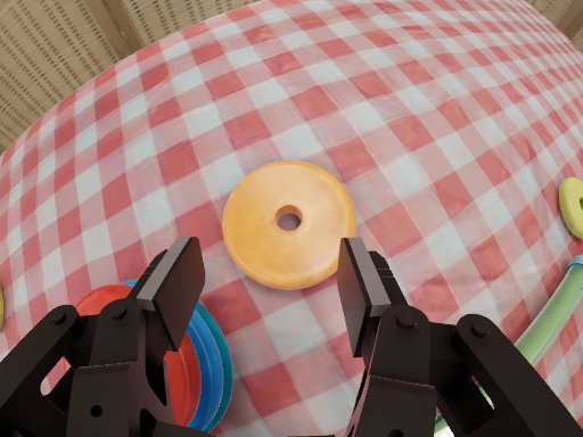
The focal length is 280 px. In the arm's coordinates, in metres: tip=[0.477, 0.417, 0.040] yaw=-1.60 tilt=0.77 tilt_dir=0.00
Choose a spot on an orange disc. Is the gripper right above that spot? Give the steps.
Orange disc: at (297, 263)
Going straight down, the gripper lands at: (280, 281)
Gap right in the image ≈ 0.010 m
Gap up in the image ≈ 0.010 m
Image right, in the arm's axes = (cos(yaw), sin(yaw)) = (cos(-1.60), sin(-1.60)) = (-0.029, -1.000)
Image up, in the arm's axes = (-sin(yaw), cos(yaw)) = (1.000, -0.029)
Move = gap right × image right + gap up × image up = 0.010 × (-0.029, -1.000) + 0.010 × (1.000, -0.029) = (0.010, -0.010) m
Goal = tip + move = (0.477, 0.417) + (0.010, -0.010) = (0.487, 0.407) m
Distance to move = √(0.010² + (-0.010)²) = 0.014 m
Lined up (within 0.02 m)? 0.014 < 0.02, so yes
